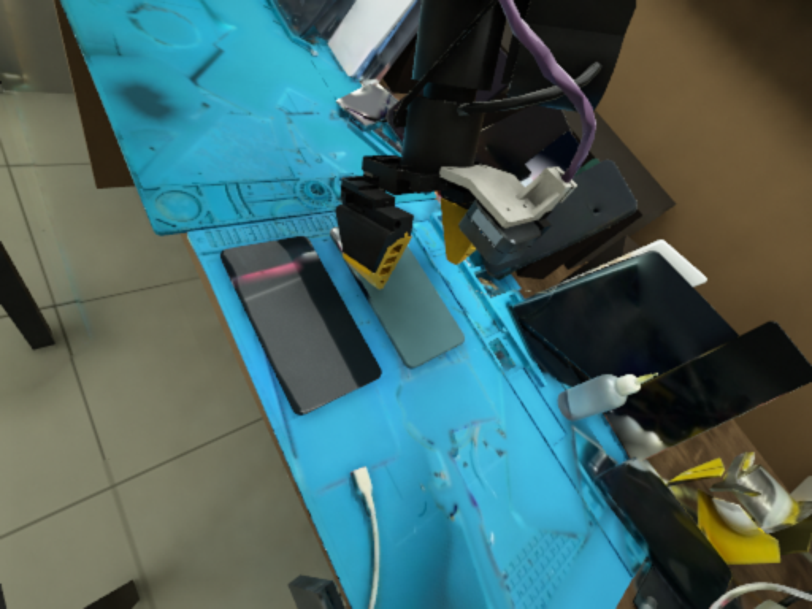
2 inches wide hole, the black screen at pixel x=310, y=322 pass or not
True or false?
false
I'm curious how long the black screen at pixel x=310, y=322 is. Answer in inches. Roughly is fine.
6 inches
Depth reading at the glossy black panel at pixel x=741, y=390? Answer in inches. Roughly is fine.
15 inches
The blue silicone mat at pixel x=271, y=390 — depth? Answer in inches. Roughly is fine.
11 inches
Let me know the depth of the black screen at pixel x=310, y=322. Answer in inches. Roughly is fine.
13 inches
